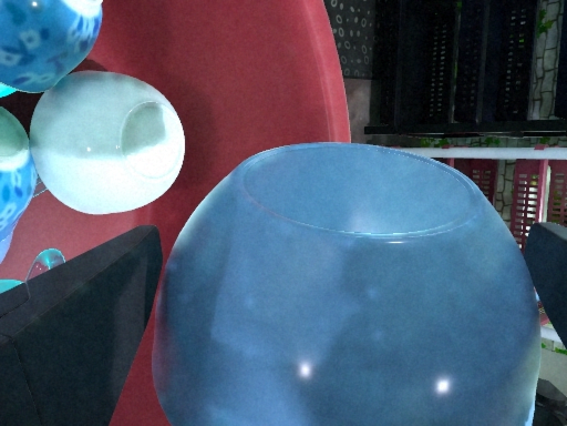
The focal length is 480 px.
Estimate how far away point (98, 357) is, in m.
0.083
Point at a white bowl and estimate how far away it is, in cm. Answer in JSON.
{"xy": [121, 142], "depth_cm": 23.5}
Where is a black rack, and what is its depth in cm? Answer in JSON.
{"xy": [476, 73], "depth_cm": 117.8}
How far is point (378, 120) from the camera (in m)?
1.529
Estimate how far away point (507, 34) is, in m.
1.372
